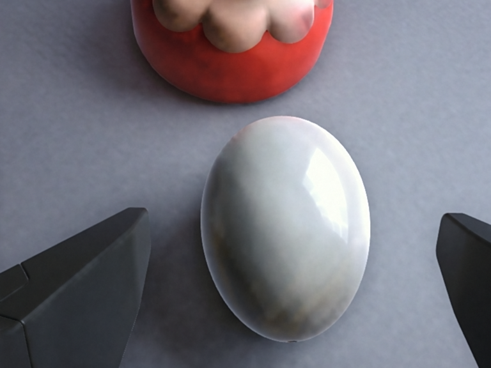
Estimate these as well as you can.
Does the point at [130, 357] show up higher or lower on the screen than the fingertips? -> lower
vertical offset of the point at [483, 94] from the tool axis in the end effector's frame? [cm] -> up by 1.1 cm
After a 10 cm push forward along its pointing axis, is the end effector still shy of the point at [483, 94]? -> no
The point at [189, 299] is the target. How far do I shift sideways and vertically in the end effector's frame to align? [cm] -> left by 2.5 cm / down by 2.7 cm
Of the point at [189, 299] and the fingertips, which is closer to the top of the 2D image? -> the fingertips
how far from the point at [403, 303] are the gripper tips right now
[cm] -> 5.0 cm
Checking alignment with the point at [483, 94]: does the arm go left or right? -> right
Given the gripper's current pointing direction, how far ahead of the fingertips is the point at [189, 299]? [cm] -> 1.3 cm
